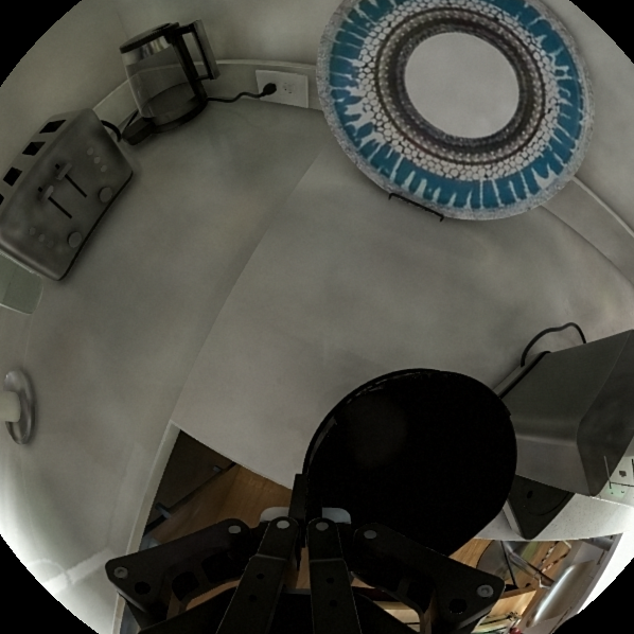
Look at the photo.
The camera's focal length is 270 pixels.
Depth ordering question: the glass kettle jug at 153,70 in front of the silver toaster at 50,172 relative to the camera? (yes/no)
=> No
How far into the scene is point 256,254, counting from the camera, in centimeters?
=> That's 37.2cm.
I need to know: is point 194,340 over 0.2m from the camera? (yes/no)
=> Yes
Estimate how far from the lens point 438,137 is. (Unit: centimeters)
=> 30.9cm, roughly.
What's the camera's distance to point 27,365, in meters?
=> 0.328m.
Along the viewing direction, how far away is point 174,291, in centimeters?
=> I'd say 36.1cm.
